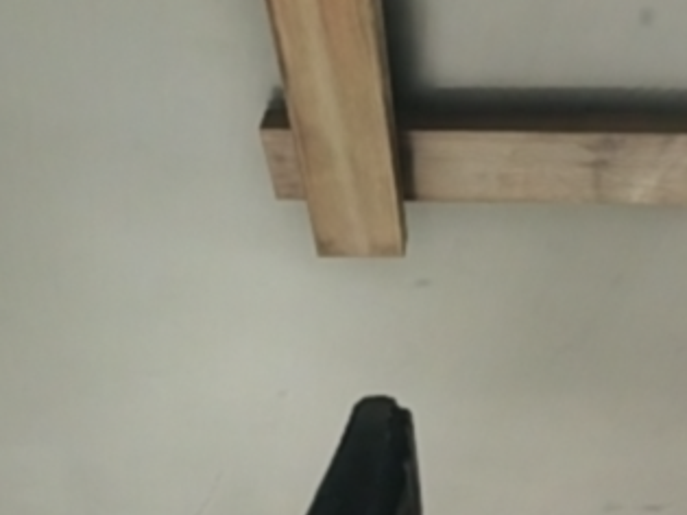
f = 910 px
The estimated depth of the surface at 568,33 from the camera is 0.164m.
From the surface at 275,295 to the surface at 86,199 it is 0.046m.
The surface at 86,199 appears at a camera distance of 0.211m.
